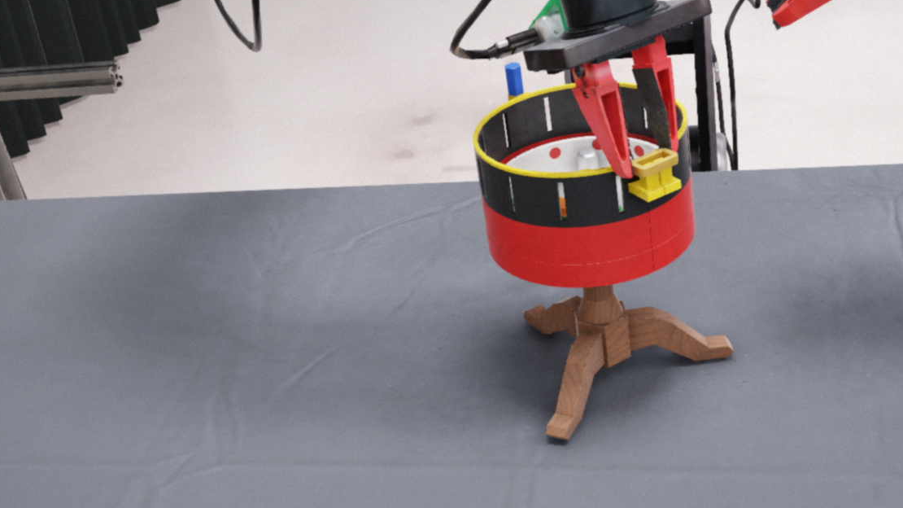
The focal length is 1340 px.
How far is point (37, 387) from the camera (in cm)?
111.2
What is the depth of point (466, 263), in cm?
118.3
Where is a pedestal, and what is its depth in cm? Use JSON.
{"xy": [597, 325], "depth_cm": 96.8}
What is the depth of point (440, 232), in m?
1.241
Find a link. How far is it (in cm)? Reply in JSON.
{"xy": [673, 159], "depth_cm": 84.0}
